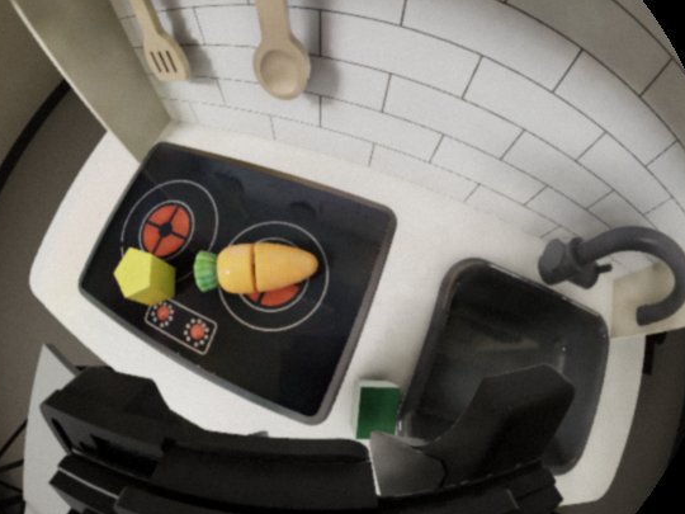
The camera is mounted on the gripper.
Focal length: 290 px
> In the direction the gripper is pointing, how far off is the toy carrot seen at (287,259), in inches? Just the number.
3.4
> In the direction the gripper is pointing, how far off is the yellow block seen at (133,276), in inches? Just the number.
2.7
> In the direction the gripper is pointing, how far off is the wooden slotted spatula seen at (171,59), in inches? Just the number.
3.6
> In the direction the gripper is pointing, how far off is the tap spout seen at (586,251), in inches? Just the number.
2.2
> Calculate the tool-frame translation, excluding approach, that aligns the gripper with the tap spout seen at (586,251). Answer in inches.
8.8 right, 3.6 up
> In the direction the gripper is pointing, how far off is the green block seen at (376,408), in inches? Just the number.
1.1
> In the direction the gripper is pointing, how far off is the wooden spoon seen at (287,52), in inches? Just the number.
2.2
